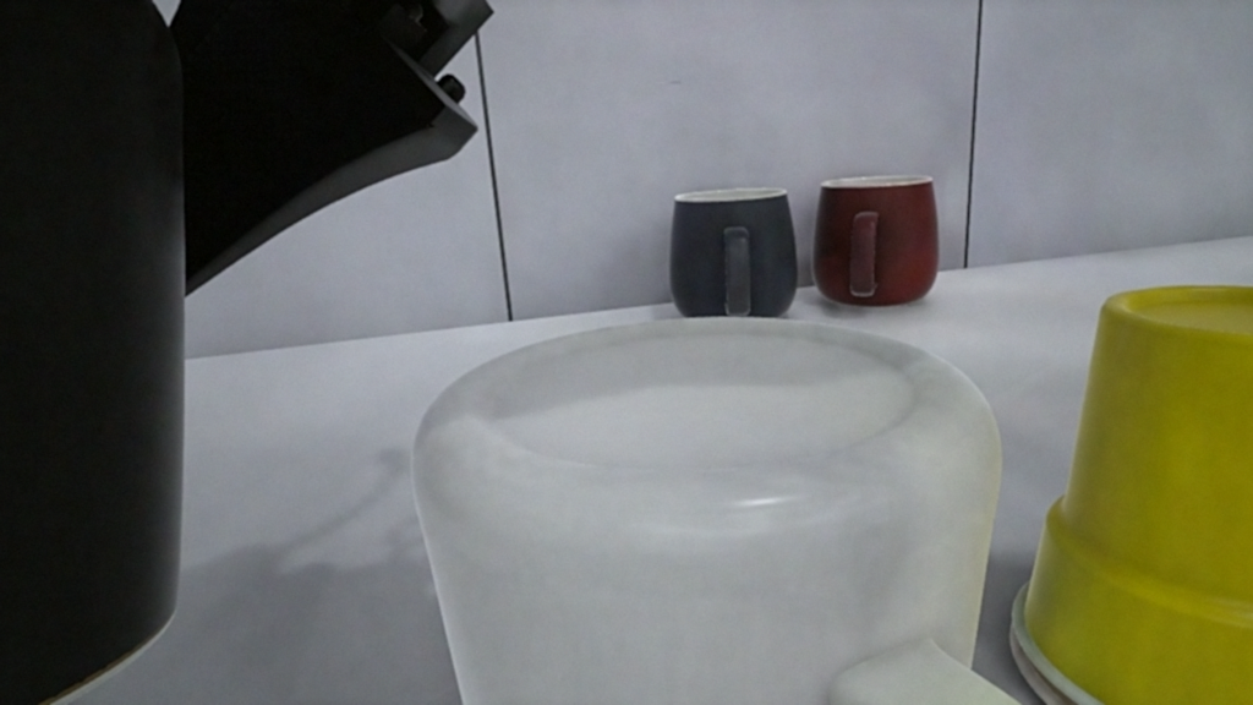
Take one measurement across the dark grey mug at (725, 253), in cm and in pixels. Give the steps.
True size ≈ 8.7 cm
Endpoints: (669, 253), (796, 253)
Size in pixels = 796 - 669 = 127 px
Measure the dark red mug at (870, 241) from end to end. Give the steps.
True size ≈ 8.8 cm
Endpoints: (812, 241), (939, 241)
Size in pixels = 939 - 812 = 127 px
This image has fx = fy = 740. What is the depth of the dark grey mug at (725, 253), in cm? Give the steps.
Depth = focal length × true size / size in pixels = 740 × 8.7 / 127 = 50.7 cm
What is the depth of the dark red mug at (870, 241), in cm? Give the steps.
Depth = focal length × true size / size in pixels = 740 × 8.8 / 127 = 51.3 cm
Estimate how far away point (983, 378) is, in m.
0.383
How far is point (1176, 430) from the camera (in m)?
0.141
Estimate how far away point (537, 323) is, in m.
0.570
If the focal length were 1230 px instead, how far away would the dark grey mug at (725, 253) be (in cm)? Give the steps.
Depth = focal length × true size / size in pixels = 1230 × 8.7 / 127 = 84.3 cm
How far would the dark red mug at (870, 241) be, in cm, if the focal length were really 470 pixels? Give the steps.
Depth = focal length × true size / size in pixels = 470 × 8.8 / 127 = 32.6 cm
